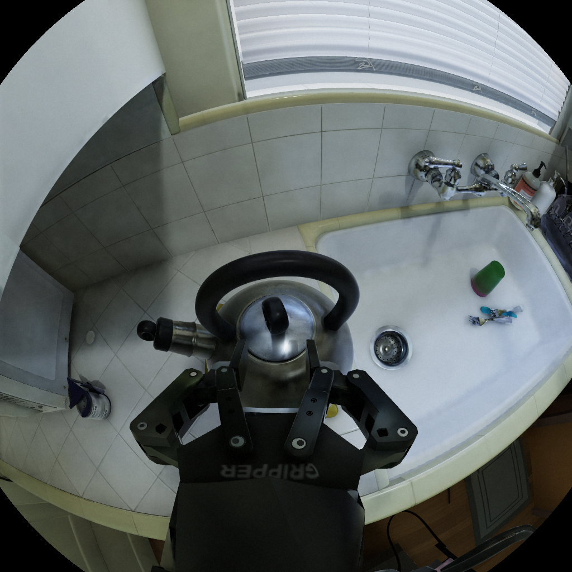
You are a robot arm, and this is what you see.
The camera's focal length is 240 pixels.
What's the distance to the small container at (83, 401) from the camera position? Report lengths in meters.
around 0.294 m

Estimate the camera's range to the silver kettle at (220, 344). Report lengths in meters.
around 0.235 m

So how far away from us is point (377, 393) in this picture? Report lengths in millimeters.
around 115 mm

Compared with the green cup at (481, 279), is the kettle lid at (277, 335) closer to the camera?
yes

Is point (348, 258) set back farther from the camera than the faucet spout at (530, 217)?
yes

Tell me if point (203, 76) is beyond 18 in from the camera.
no

